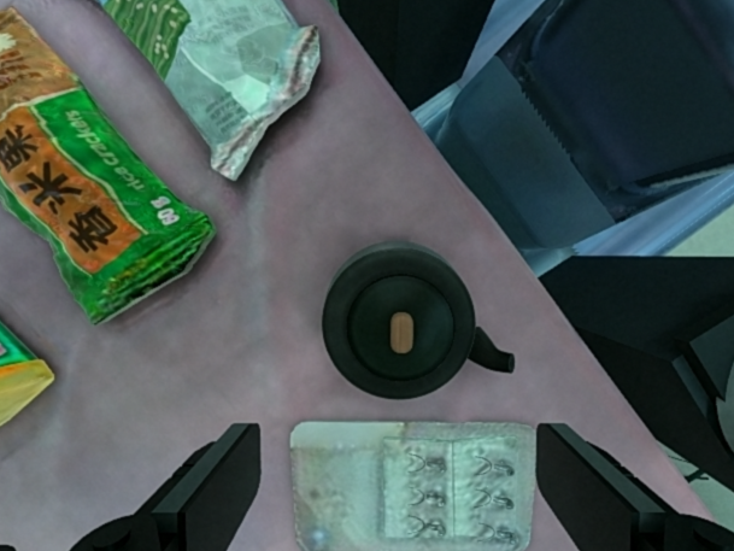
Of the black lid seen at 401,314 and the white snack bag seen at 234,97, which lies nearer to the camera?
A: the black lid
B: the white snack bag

A: the black lid

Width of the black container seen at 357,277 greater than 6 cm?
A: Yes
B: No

A: Yes

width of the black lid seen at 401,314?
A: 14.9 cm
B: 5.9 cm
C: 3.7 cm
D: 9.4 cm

B: 5.9 cm

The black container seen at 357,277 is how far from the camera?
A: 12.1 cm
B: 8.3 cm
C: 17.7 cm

C: 17.7 cm

